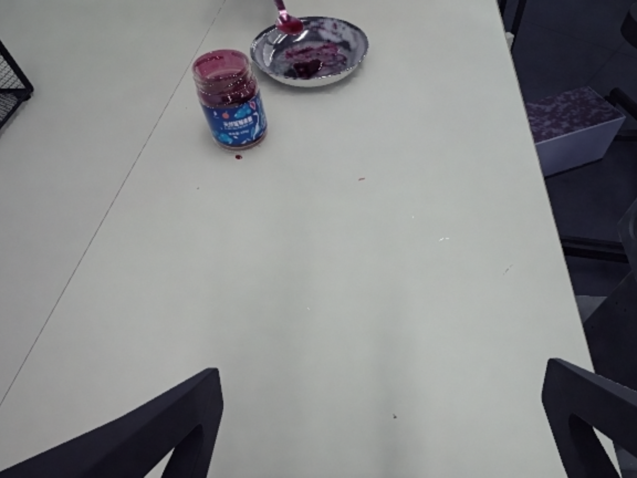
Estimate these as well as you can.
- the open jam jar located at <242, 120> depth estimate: 41 cm.
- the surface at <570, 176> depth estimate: 138 cm.
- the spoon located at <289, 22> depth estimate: 49 cm.
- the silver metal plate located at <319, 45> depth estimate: 55 cm.
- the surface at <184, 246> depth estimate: 38 cm.
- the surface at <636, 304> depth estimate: 48 cm.
